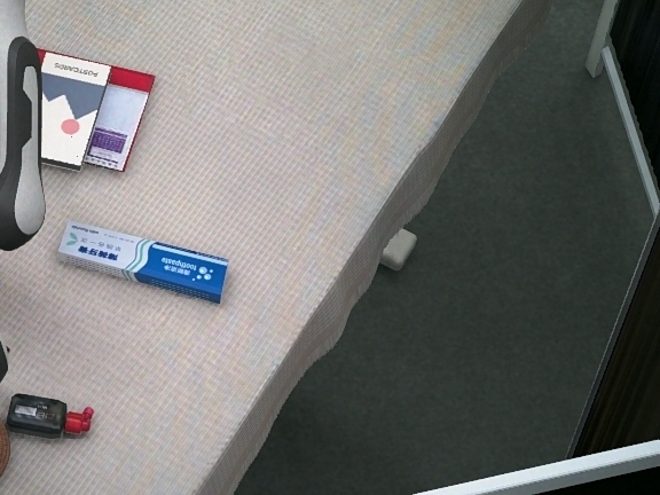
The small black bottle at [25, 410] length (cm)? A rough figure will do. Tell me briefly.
The estimated length of the small black bottle at [25, 410] is 8 cm.

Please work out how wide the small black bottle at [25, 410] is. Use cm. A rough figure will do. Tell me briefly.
For the small black bottle at [25, 410], the width is 5 cm.

